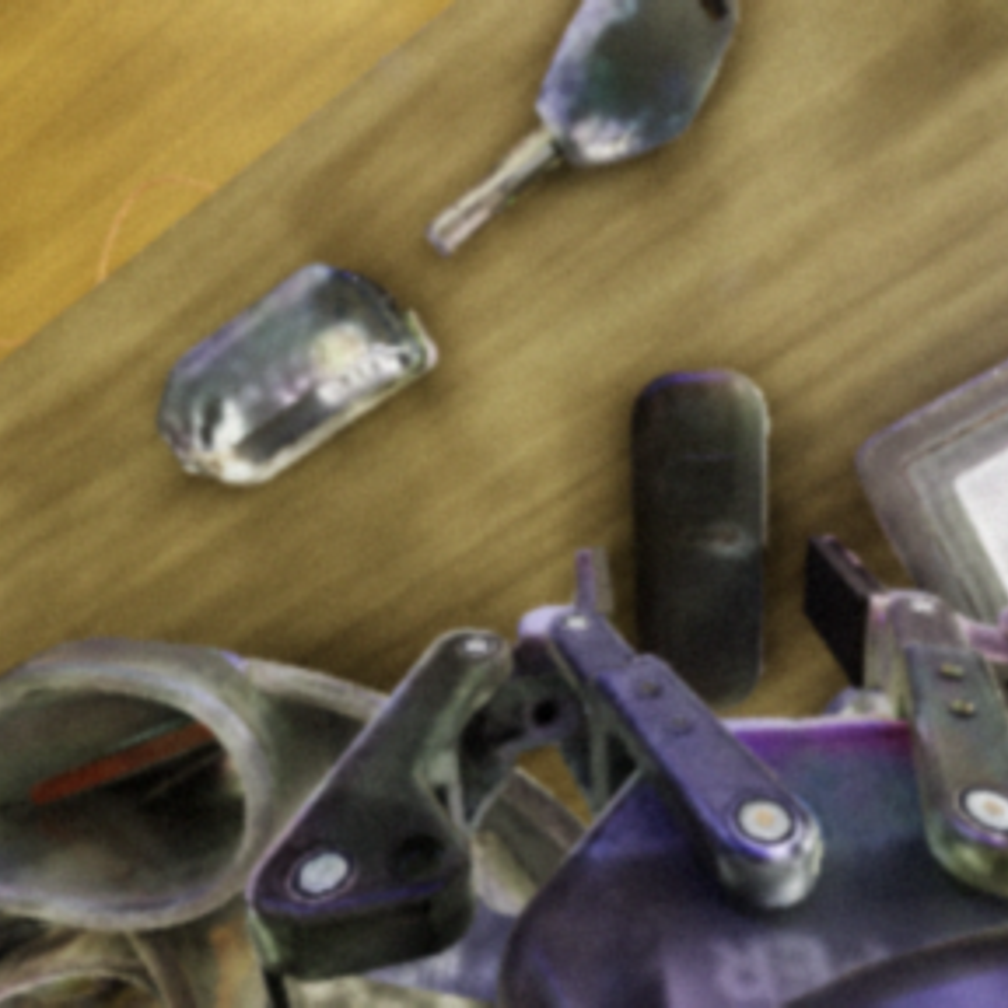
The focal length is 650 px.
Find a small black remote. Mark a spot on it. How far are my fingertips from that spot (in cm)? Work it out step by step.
Where the fingertips would meet: pixel (704, 574), depth ~ 17.3 cm
Small black remote: pixel (698, 509), depth ~ 16.7 cm
Ahead = object depth - fingertip depth = 16.7 - 17.3 = -0.6 cm
Right of the fingertips ~ -0.2 cm
Down from the fingertips ~ -1.7 cm
Straight-line distance = sqrt(ahead**2 + right**2 + down**2) = sqrt((-0.6)**2 + (-0.2)**2 + (-1.7)**2) = 1.8 cm
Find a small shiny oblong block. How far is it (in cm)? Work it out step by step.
Location: (334, 337)
Edges: (171, 450), (396, 297)
Span in the image = sqrt((396 - 171)**2 + (450 - 297)**2) = 272 px
Actual span ~ 7.0 cm
Distance from the camera = focal length * actual span / span in the image = 650 * 7.0 / 272 = 16.7 cm
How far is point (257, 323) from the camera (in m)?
0.16
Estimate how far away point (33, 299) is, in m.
0.93
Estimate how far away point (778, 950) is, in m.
0.07
